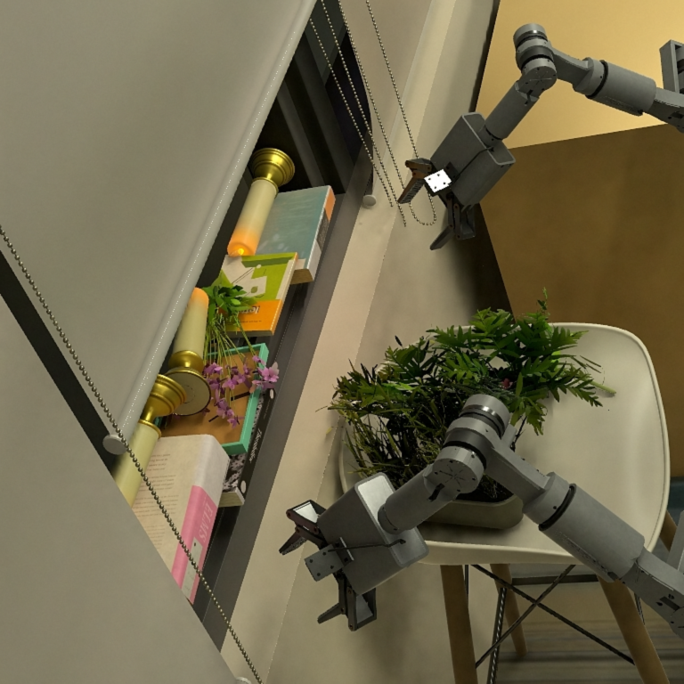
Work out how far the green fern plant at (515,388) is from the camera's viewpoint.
1.65 metres.
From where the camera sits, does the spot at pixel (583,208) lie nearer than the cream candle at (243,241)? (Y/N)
N.
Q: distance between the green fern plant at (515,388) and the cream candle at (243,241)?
0.47 metres.
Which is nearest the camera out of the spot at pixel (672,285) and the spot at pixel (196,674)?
The spot at pixel (196,674).
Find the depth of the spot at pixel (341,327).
1.94 metres.
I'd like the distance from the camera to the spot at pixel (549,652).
2.44 metres.
